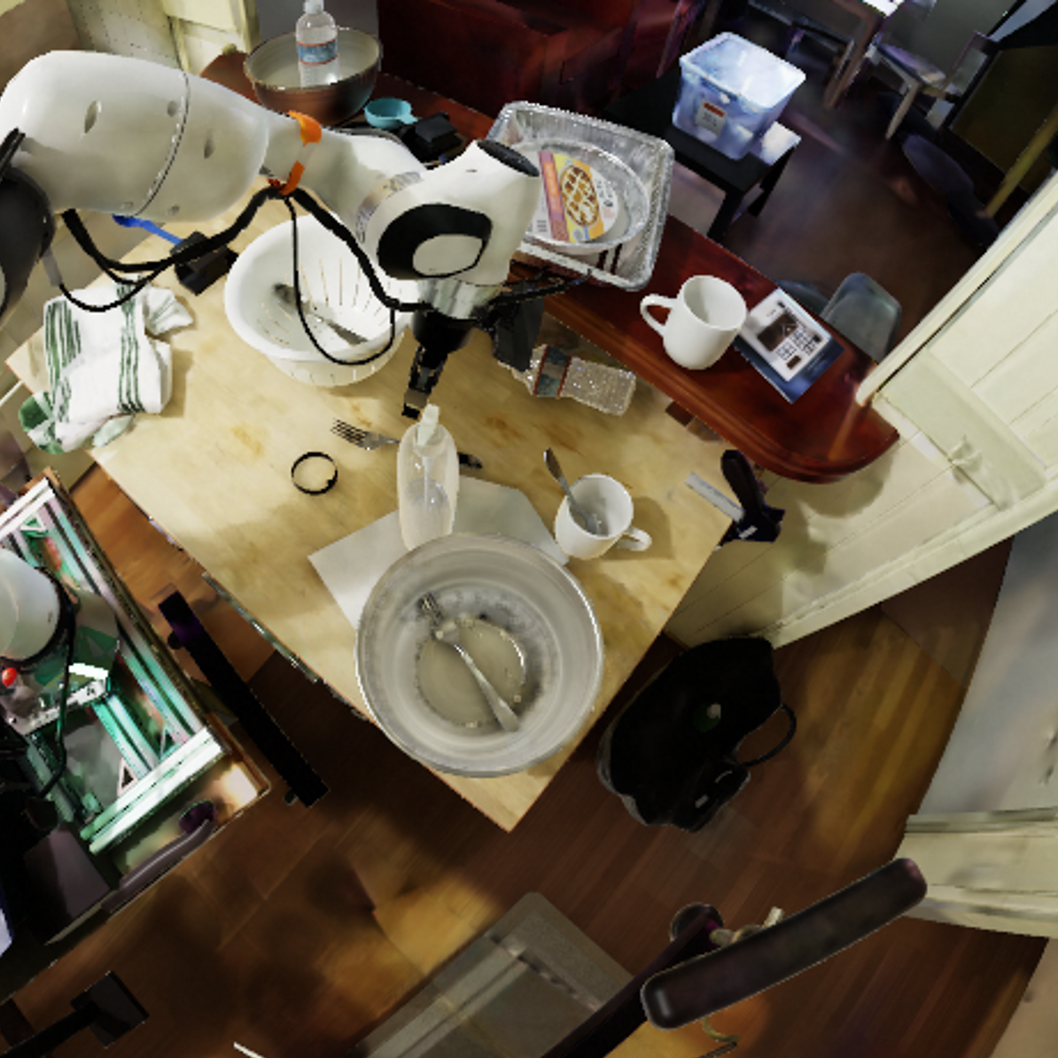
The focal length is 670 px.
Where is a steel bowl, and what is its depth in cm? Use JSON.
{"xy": [489, 593], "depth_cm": 80.2}
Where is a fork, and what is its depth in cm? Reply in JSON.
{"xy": [444, 634], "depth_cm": 78.8}
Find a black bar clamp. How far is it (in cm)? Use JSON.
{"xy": [747, 529], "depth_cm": 87.2}
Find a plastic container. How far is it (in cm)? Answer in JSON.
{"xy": [721, 74], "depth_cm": 165.4}
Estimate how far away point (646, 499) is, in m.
0.89
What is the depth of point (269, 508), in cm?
85.8
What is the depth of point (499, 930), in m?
1.49
